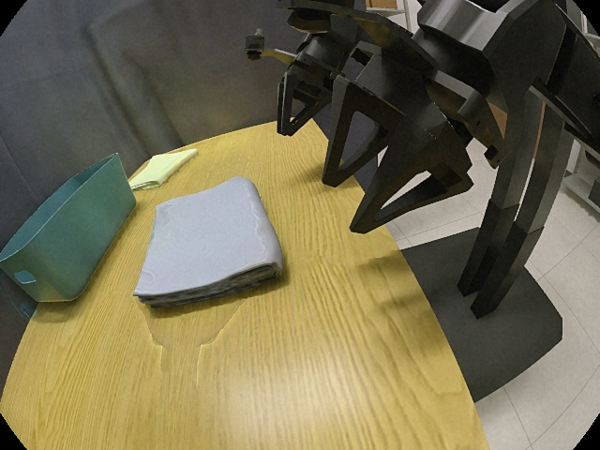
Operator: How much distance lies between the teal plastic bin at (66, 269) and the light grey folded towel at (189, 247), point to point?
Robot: approx 8.2in
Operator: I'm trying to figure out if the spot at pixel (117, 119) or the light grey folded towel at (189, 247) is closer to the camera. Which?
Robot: Pretty sure it's the light grey folded towel at (189, 247).
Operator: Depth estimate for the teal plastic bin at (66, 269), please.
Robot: About 8.7in from the camera.
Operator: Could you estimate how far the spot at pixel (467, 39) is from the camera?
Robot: It's roughly 2.7in from the lens.
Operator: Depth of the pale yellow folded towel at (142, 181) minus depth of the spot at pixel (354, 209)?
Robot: The gap is 8.4in.
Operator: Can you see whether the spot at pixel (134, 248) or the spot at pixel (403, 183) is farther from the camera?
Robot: The more distant is the spot at pixel (134, 248).
